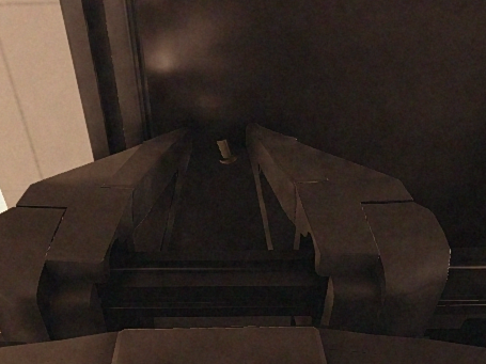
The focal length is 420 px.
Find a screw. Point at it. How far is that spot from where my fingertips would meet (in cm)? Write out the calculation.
Where the fingertips would meet: pixel (218, 138), depth: about 16.7 cm
Screw: pixel (223, 141), depth: about 16.8 cm
Forward = object depth - fingertip depth = 16.8 - 16.7 = 0.1 cm
Right of the fingertips: about 0.2 cm
Down from the fingertips: about 0.1 cm
Distance = sqrt(forward^2 + right^2 + down^2) = sqrt(0.1^2 + 0.2^2 + 0.1^2) = 0.2 cm
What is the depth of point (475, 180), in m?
0.18
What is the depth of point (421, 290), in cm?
7.9
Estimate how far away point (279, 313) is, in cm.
8.9
